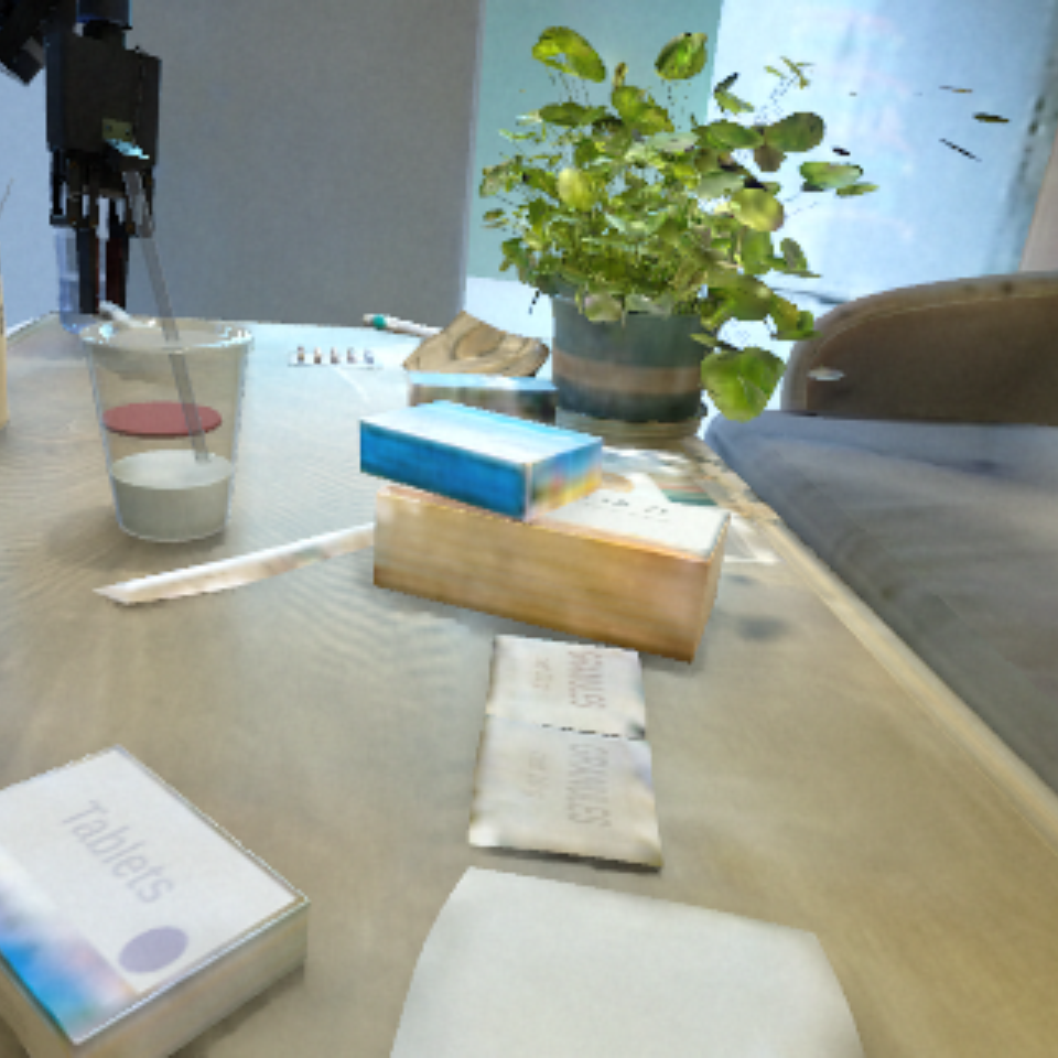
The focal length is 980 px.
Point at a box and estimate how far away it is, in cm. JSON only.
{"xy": [600, 576], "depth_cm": 44.7}
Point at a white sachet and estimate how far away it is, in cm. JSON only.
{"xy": [573, 682], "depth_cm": 41.3}
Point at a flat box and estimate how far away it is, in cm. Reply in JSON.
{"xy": [137, 894], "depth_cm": 26.1}
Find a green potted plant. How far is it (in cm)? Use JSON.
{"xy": [633, 282], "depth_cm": 72.9}
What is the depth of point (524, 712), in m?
0.390
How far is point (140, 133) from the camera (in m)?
0.887
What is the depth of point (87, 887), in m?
0.262
